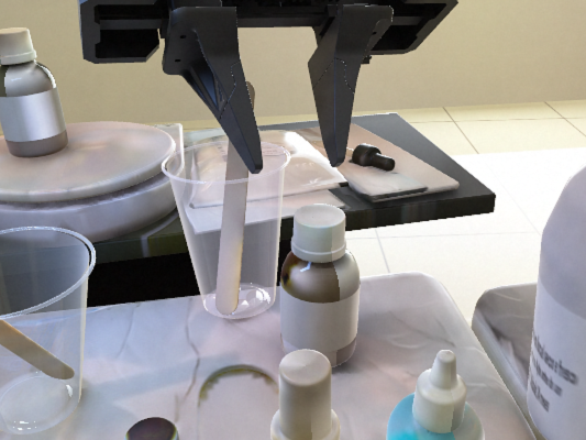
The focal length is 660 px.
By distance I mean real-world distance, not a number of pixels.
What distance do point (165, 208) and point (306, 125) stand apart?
0.235 meters

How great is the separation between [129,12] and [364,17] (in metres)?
0.112

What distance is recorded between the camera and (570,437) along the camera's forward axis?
301 mm

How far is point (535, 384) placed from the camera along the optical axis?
0.313 m

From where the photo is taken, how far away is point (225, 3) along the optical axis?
32.6cm

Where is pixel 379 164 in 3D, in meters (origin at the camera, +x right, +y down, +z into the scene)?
(0.067, -0.043, 0.507)

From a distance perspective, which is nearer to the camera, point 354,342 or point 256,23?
point 256,23

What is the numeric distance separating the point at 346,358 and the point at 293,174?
181 mm

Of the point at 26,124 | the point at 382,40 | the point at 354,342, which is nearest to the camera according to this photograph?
the point at 354,342

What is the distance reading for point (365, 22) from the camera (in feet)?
1.054

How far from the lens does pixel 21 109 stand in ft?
1.474

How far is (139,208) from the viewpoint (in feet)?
1.427

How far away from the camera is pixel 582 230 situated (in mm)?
255

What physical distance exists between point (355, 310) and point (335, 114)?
102 mm

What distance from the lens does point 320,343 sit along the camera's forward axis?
0.341 m

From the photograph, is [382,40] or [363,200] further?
[363,200]

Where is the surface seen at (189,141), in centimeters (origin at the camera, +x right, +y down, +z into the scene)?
(-9.4, -7.1, 60.0)
